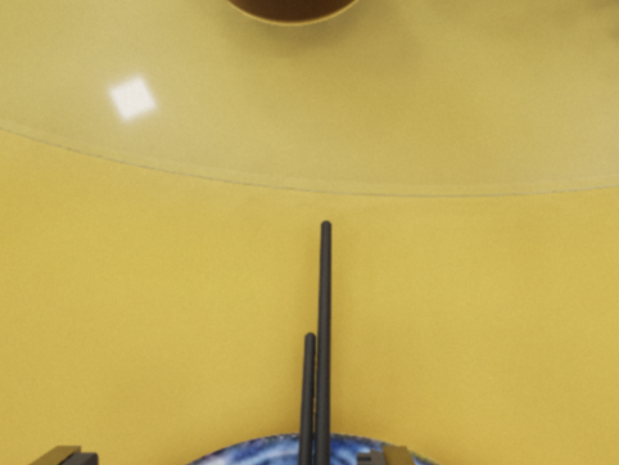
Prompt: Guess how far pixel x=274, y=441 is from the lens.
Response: about 21.5 centimeters

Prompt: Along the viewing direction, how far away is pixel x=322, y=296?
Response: about 22.9 centimeters

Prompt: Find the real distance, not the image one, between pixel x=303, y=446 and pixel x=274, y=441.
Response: about 1.1 centimeters

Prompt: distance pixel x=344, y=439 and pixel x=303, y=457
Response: about 1.4 centimeters

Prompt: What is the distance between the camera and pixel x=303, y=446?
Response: about 21.0 centimeters

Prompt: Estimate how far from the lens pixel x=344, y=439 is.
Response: about 21.4 centimeters

